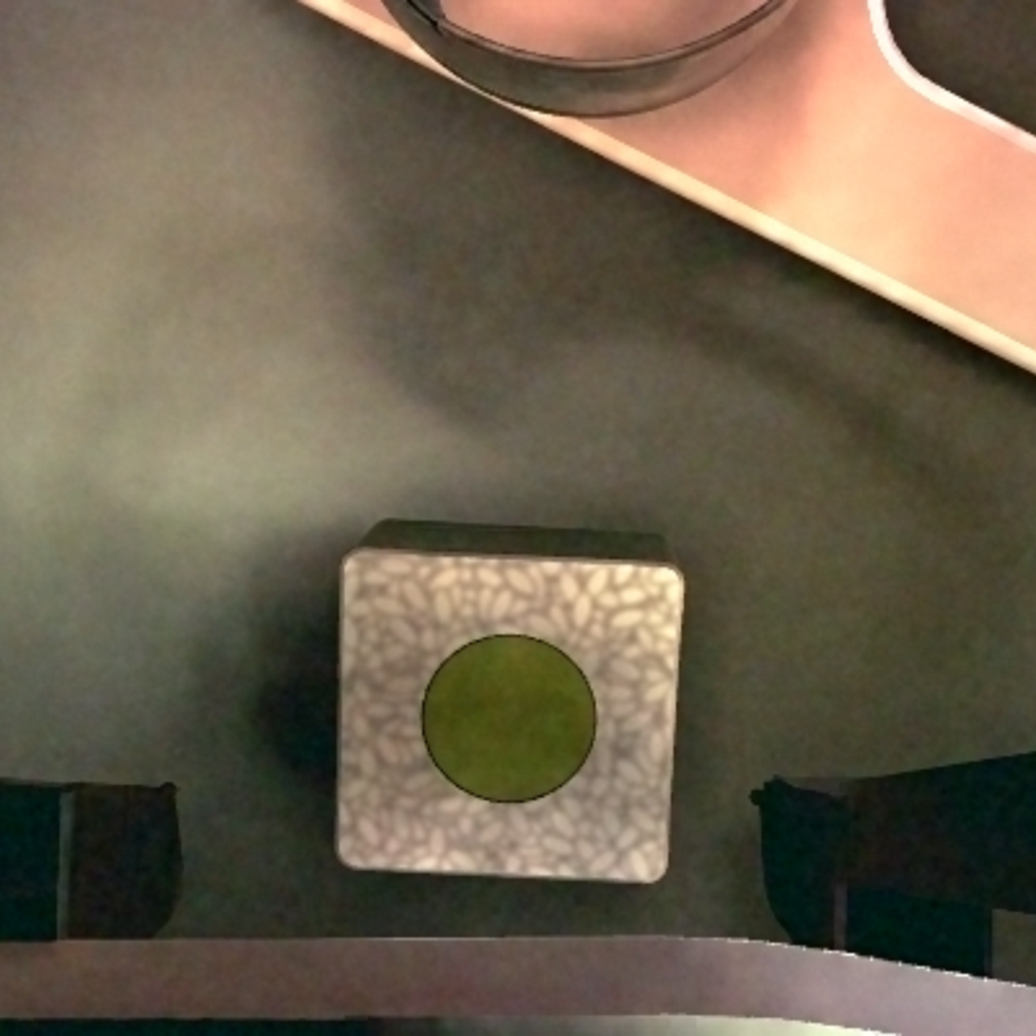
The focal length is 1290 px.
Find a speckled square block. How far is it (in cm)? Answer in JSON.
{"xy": [560, 633], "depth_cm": 14.0}
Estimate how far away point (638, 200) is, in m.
0.153
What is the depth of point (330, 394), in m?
0.157
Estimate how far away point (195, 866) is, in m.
0.168
